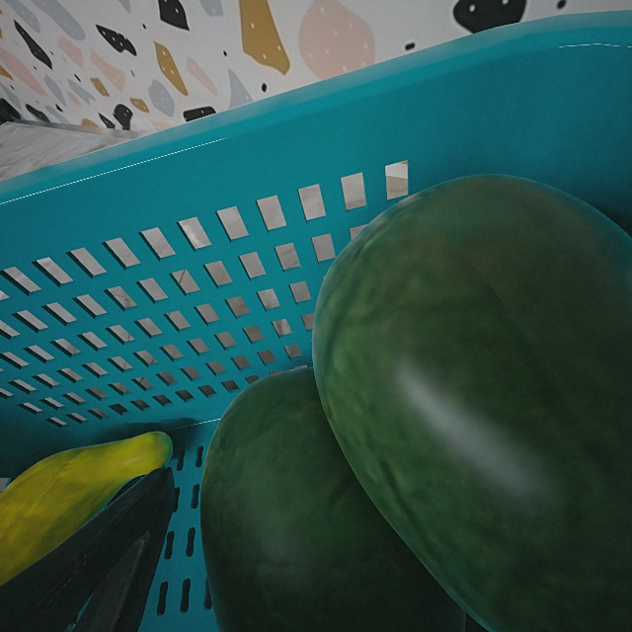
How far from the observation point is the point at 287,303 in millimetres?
95

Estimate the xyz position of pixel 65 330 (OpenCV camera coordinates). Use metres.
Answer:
(-0.082, 0.005, 0.096)

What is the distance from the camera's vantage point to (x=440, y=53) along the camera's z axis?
0.058 metres

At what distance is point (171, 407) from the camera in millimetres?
132

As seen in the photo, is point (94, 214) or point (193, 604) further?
point (193, 604)

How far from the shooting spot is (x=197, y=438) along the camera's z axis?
5.33 inches

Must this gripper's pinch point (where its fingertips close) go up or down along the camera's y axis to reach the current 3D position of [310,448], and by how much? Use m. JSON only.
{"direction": "up", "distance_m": 0.024}

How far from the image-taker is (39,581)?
0.052 meters

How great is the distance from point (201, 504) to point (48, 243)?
7.7 centimetres

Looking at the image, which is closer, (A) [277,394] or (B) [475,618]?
(B) [475,618]

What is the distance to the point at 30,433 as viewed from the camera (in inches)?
5.25

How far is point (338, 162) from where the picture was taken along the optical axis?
2.62 inches

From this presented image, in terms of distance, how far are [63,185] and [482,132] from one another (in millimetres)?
94

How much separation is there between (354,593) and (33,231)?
0.345 feet

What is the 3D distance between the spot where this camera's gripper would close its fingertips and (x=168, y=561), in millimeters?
69

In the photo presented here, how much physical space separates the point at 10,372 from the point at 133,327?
0.056m

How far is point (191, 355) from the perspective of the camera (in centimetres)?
10.9

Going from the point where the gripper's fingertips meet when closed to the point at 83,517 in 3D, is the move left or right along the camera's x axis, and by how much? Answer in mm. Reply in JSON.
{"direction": "left", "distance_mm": 87}

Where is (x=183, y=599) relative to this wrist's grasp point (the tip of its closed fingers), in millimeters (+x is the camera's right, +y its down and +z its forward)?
(-44, 48, 12)

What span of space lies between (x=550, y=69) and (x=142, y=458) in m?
0.165

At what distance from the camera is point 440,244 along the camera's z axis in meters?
0.038

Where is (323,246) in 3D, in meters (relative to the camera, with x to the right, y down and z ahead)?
(0.005, -0.045, 0.189)

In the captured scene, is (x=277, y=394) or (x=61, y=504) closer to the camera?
(x=277, y=394)

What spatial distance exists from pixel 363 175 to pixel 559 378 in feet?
0.190

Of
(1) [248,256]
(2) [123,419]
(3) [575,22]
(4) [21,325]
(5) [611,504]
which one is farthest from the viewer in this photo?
(1) [248,256]

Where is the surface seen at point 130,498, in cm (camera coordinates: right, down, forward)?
(-4.8, 4.7, 7.6)

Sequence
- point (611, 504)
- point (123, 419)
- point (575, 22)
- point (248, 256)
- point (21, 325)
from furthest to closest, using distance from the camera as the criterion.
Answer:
point (248, 256)
point (123, 419)
point (21, 325)
point (575, 22)
point (611, 504)
